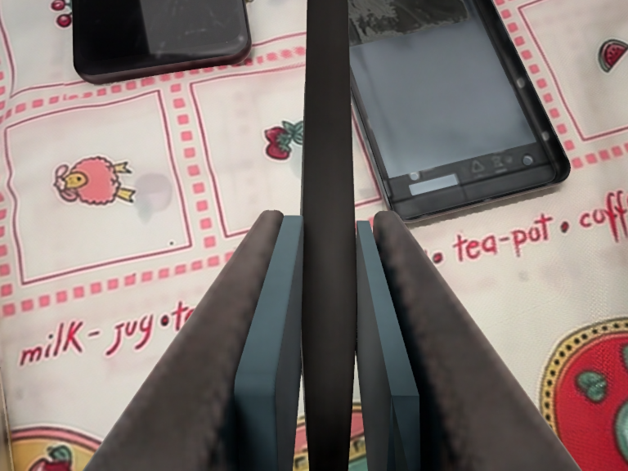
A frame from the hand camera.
the black tweezers located at 329,75 vs point 164,75 farther	Point 164,75
point 96,424 z-depth	16.0 cm
real distance the black tweezers located at 329,75 to point 55,464	15.7 cm
point 284,41 depth estimate	20.9 cm
nearer the camera, point 187,49 or point 55,464	Point 55,464
real distance point 83,293 to point 284,41	13.8 cm
